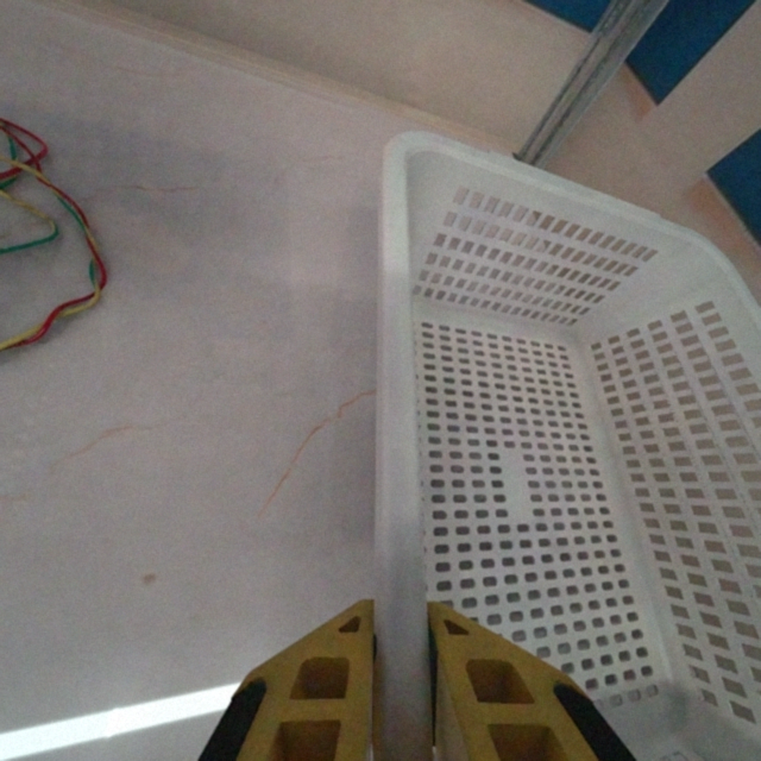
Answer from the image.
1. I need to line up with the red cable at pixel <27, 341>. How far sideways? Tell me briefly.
Estimate: 0.218 m left.
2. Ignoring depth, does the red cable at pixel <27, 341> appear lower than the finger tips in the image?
No.
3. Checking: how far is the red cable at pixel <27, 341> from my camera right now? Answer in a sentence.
The camera is 0.163 m from the red cable at pixel <27, 341>.
